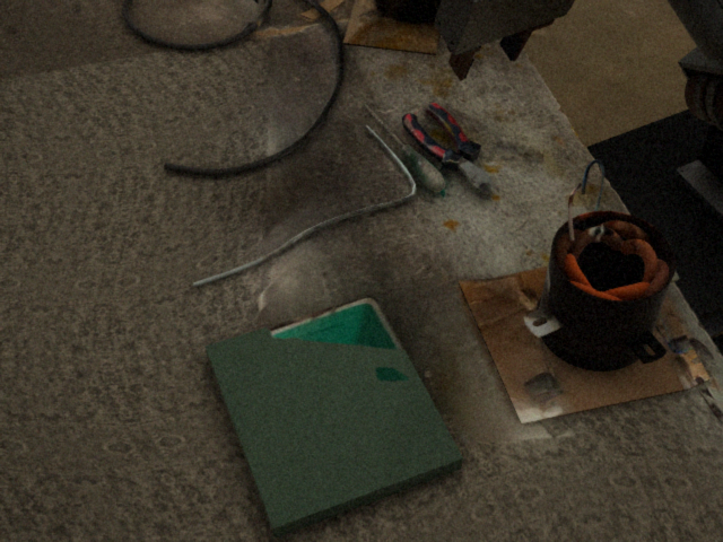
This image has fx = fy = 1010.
Input: Can you tell how far the black stator at (633, 317) is from the camera? (in centimeters)
Output: 99 centimeters
Input: How far from the camera would you say the black thick cable at (336, 31) is? (in centimeters)
Output: 142 centimeters
Input: Along the viewing direction, how far away is the cardboard sheet at (375, 31)? (in centimeters)
Output: 144 centimeters
Input: Pixel (306, 434) vs pixel (572, 147): is the first one nearer the camera? Reply YES or NO.
Output: YES
Input: In this picture, how far from the camera is the green handled screwdriver at (426, 169)? (in centimeters)
Output: 123 centimeters
Input: Less than 96 centimeters from the camera: is that where pixel (670, 117) is? Reply YES or NO.
Output: NO
Input: Judge whether pixel (330, 449) lies more than 200 centimeters away from the camera. Reply YES or NO.
Output: NO
